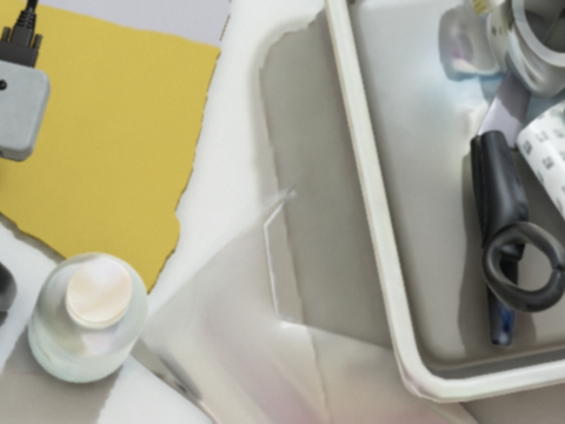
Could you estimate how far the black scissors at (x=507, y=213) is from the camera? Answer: 1.46 m.
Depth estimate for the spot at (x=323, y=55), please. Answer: 1.53 m.
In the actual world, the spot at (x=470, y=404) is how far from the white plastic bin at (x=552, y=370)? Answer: 0.09 m.
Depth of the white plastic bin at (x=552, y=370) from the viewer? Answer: 1.42 m.
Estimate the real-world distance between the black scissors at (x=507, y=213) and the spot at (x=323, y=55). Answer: 0.16 m.
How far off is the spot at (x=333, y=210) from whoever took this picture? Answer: 1.51 m.
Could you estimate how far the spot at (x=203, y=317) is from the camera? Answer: 1.47 m.
